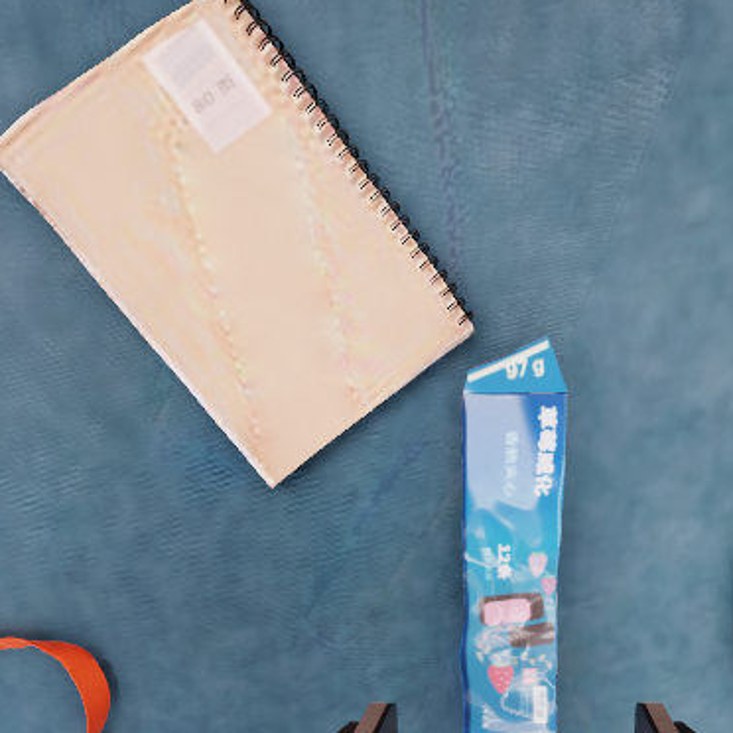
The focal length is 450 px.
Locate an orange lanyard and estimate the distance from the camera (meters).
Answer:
(62, 651), 0.296 meters

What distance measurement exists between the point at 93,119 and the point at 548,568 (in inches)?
12.88

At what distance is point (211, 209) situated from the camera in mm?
311

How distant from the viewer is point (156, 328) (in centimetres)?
30.9

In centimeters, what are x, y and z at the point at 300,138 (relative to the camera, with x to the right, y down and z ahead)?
(-2.1, -10.8, 30.7)

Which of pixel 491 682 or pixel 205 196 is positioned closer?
pixel 491 682

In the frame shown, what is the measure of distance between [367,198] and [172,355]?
138mm

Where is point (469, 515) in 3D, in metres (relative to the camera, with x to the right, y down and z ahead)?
(0.053, 0.078, 0.214)

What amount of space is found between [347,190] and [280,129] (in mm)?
43

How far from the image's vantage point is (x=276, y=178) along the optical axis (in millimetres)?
306

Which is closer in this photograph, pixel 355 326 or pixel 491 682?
pixel 491 682

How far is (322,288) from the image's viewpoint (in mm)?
292

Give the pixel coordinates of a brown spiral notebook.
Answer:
[138, 170]

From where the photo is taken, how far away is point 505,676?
202 millimetres

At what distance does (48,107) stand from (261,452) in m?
0.192

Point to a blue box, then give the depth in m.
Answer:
(501,623), 0.206 m

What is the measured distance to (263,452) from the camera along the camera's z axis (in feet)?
0.937

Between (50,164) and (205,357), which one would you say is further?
(50,164)

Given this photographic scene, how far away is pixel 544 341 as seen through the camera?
221 mm

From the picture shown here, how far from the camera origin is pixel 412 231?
0.285 meters
